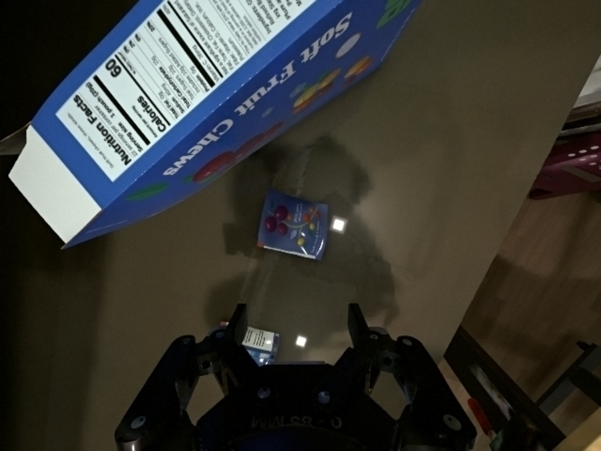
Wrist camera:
**would 0.04 metres of forward travel leave the gripper short of the blue packet at <293, 220>
Write 1 for yes and 0 for no.**
1

**would 0.25 metres of forward travel leave the gripper short of pixel <136, 318>
Write 1 for yes and 0 for no.**
0

**would 0.14 metres of forward travel leave the gripper short of pixel <388, 111>
Write 1 for yes and 0 for no.**
0

**would 0.12 metres of forward travel leave the gripper short of pixel <349, 220>
Write 1 for yes and 0 for no.**
0

**With respect to the gripper, is pixel <136, 318> located on the left or on the right?**
left

**In the wrist image, what vertical offset does the blue packet at <293, 220> have from the end effector's pointing axis?**
up by 0.061 metres

